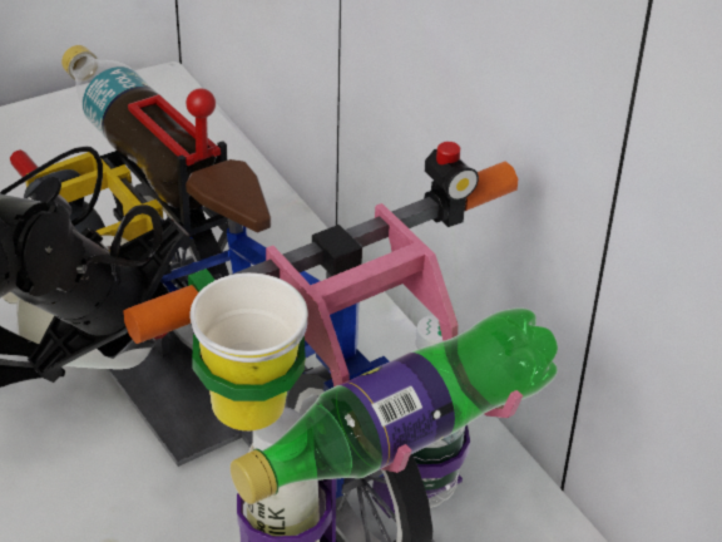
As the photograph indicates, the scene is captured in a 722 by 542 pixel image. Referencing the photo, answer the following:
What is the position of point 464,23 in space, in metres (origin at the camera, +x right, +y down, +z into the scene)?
(0.083, -0.200, 1.087)

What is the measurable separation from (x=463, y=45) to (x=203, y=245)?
280 mm

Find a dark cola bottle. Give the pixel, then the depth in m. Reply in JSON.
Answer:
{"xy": [105, 100], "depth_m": 1.191}

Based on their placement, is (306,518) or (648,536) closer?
(306,518)

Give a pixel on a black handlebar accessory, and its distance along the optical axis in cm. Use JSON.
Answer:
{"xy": [456, 185], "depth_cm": 97.2}

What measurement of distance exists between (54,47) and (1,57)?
6.4cm

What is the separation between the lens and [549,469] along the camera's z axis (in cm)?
119.7

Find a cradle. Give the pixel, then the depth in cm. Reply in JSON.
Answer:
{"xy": [334, 297], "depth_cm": 91.0}

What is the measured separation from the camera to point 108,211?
1.471 meters

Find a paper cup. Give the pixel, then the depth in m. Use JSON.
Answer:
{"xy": [231, 314], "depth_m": 0.894}

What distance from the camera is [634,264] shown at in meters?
0.986

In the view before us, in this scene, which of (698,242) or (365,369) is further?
(365,369)

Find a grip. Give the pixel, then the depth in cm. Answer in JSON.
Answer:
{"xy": [161, 323], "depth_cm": 88.4}

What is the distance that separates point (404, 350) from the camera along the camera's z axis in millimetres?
1315

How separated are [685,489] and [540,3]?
380 millimetres

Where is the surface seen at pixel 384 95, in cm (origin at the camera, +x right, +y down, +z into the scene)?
(2.2, -16.2, 125.1)

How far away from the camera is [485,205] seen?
114.9 cm

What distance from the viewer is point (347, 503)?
1124 millimetres

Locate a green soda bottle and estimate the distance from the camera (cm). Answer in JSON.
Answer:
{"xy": [339, 432], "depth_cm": 85.5}

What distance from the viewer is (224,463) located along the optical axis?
119.7 centimetres

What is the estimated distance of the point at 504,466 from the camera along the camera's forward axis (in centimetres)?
120.4

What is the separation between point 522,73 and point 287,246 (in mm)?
463

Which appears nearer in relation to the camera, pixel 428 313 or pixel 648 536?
pixel 648 536
